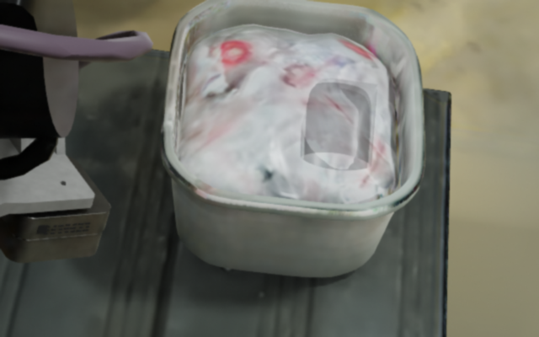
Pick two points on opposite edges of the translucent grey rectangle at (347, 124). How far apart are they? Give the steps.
Actual size ≈ 3.9 cm
Endpoints: (302, 121), (374, 127)
Size in pixels = √((374 - 302)² + (127 - 121)²) = 72 px
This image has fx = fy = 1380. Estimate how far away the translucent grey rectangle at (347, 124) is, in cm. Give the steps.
Depth = focal length × actual size / size in pixels = 1380 × 3.9 / 72 = 74.8 cm
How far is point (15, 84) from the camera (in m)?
0.439
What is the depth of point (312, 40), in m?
0.797
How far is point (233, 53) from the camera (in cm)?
77.1
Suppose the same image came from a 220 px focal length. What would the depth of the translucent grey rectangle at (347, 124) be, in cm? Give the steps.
Depth = focal length × actual size / size in pixels = 220 × 3.9 / 72 = 11.9 cm
